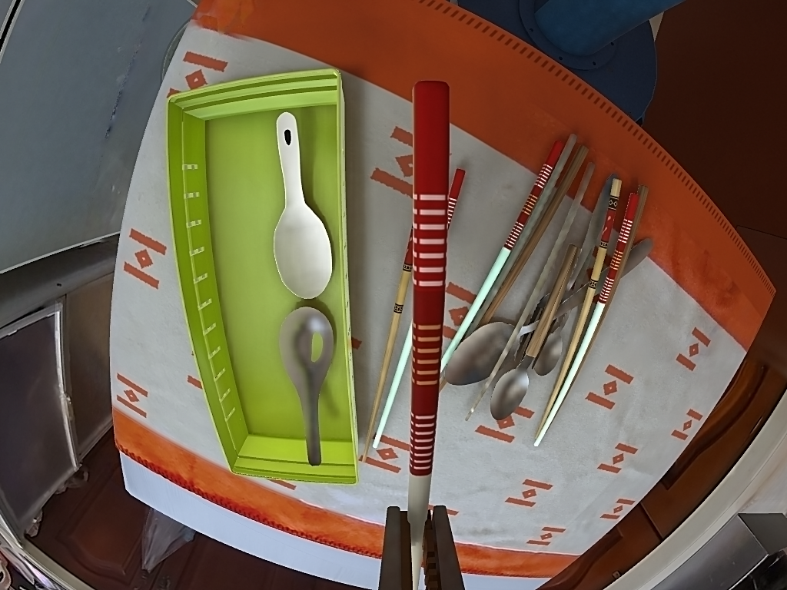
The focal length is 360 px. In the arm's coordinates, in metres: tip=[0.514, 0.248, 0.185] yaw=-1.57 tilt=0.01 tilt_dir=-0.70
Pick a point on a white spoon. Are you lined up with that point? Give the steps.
White spoon: at (294, 229)
Where the gripper would land: (401, 319)
Gap right in the picture ≈ -0.075 m
Gap up in the picture ≈ 0.070 m
Picture right, in the arm's axes = (cos(yaw), sin(yaw)) = (cos(-1.57), sin(-1.57)) = (0.001, -1.000)
Picture up, in the arm's axes = (-sin(yaw), cos(yaw)) = (1.000, 0.001)
Move = gap right × picture right + gap up × picture up = -0.075 × (0.001, -1.000) + 0.070 × (1.000, 0.001) = (0.070, 0.075) m
Target = tip + move = (0.514, 0.248) + (0.070, 0.075) = (0.584, 0.323) m
Distance to move = √(0.070² + 0.075²) = 0.103 m
Lined up (within 0.02 m)? 0.103 ≥ 0.02, so no
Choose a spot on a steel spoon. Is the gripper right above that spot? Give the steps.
Steel spoon: at (513, 381)
Where the gripper would land: (401, 319)
Gap right in the picture ≈ 0.091 m
Gap up in the picture ≈ -0.051 m
Picture right, in the arm's axes = (cos(yaw), sin(yaw)) = (cos(-1.57), sin(-1.57)) = (0.001, -1.000)
Picture up, in the arm's axes = (-sin(yaw), cos(yaw)) = (1.000, 0.001)
Move = gap right × picture right + gap up × picture up = 0.091 × (0.001, -1.000) + (-0.051) × (1.000, 0.001) = (-0.051, -0.091) m
Target = tip + move = (0.514, 0.248) + (-0.051, -0.091) = (0.463, 0.157) m
Distance to move = √((-0.051)² + (-0.091)²) = 0.104 m
Lined up (within 0.02 m)? 0.104 ≥ 0.02, so no
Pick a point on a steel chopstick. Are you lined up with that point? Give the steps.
Steel chopstick: at (544, 273)
Where the gripper would land: (401, 319)
Gap right in the picture ≈ 0.104 m
Gap up in the picture ≈ 0.039 m
Picture right, in the arm's axes = (cos(yaw), sin(yaw)) = (cos(-1.57), sin(-1.57)) = (0.001, -1.000)
Picture up, in the arm's axes = (-sin(yaw), cos(yaw)) = (1.000, 0.001)
Move = gap right × picture right + gap up × picture up = 0.104 × (0.001, -1.000) + 0.039 × (1.000, 0.001) = (0.039, -0.104) m
Target = tip + move = (0.514, 0.248) + (0.039, -0.104) = (0.553, 0.144) m
Distance to move = √(0.039² + (-0.104)²) = 0.111 m
Lined up (within 0.02 m)? 0.111 ≥ 0.02, so no
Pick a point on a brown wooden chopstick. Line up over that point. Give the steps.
Brown wooden chopstick: at (642, 193)
Where the gripper would land: (401, 319)
Gap right in the picture ≈ 0.178 m
Gap up in the picture ≈ 0.106 m
Picture right, in the arm's axes = (cos(yaw), sin(yaw)) = (cos(-1.57), sin(-1.57)) = (0.001, -1.000)
Picture up, in the arm's axes = (-sin(yaw), cos(yaw)) = (1.000, 0.001)
Move = gap right × picture right + gap up × picture up = 0.178 × (0.001, -1.000) + 0.106 × (1.000, 0.001) = (0.106, -0.178) m
Target = tip + move = (0.514, 0.248) + (0.106, -0.178) = (0.620, 0.070) m
Distance to move = √(0.106² + (-0.178)²) = 0.207 m
Lined up already (within 0.02 m)? 0.207 ≥ 0.02, so no
